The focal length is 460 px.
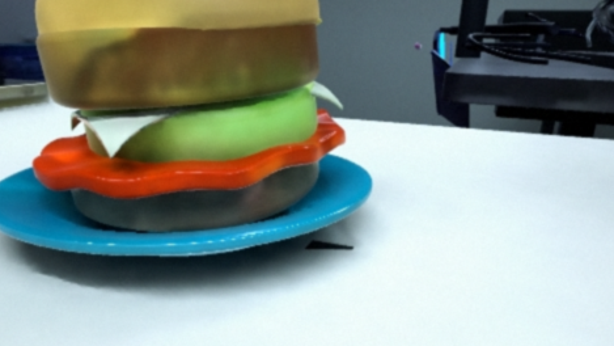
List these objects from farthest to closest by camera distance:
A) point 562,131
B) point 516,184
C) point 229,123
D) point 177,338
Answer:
point 562,131 > point 516,184 > point 229,123 > point 177,338

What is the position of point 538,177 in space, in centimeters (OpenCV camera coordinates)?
(8.7, 0.2, 17.9)

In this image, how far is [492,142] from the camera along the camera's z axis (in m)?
0.24

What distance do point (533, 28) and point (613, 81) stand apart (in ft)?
1.69

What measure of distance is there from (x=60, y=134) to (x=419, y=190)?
17.7 cm

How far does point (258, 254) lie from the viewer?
10.3 cm

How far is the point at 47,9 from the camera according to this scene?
90 millimetres

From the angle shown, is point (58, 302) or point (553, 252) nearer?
point (58, 302)

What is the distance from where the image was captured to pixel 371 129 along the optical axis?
0.27m

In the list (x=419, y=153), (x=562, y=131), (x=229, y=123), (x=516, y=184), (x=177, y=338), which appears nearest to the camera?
(x=177, y=338)

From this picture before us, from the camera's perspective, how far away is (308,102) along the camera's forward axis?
0.353 feet

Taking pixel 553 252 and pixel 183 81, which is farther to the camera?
pixel 553 252

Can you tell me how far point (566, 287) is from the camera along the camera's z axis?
0.316 feet

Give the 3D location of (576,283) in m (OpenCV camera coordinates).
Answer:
(0.055, 0.023, 0.098)

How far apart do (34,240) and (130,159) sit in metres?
0.03

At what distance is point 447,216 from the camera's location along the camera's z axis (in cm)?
13.3

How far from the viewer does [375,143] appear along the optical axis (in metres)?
0.23

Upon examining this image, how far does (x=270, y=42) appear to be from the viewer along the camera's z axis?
0.09 metres

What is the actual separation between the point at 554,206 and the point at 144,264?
12.2 cm

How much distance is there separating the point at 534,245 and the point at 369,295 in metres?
0.05

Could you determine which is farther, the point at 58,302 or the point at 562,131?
the point at 562,131

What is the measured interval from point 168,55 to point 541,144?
8.41 inches

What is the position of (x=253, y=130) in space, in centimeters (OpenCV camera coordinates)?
(-1.1, -0.9, 9.6)
